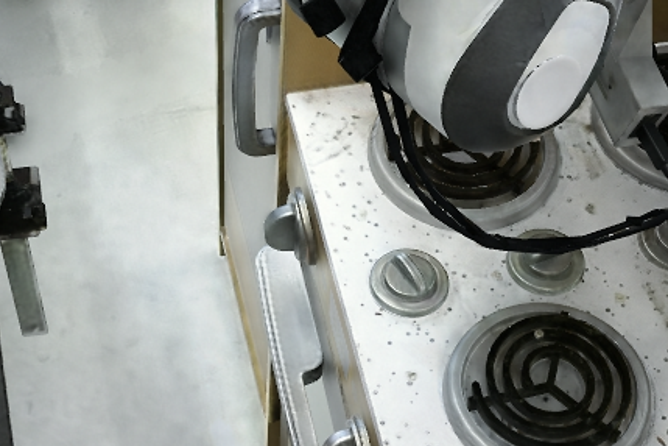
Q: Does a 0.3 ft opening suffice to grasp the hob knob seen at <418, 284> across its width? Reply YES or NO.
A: YES.
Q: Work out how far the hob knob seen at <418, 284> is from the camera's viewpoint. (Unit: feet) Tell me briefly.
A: Its depth is about 4.0 ft.
